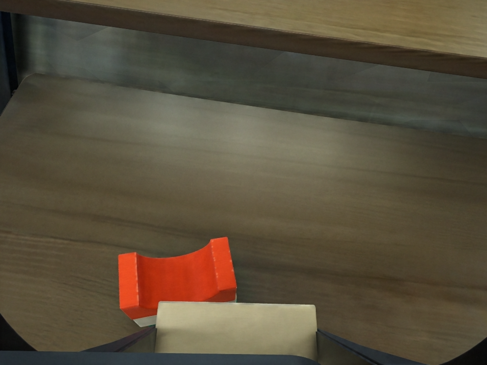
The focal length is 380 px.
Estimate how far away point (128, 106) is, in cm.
37.7
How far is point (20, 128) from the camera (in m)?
0.36
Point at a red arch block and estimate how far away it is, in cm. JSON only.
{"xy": [138, 282], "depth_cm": 20.0}
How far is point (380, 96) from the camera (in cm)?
37.1
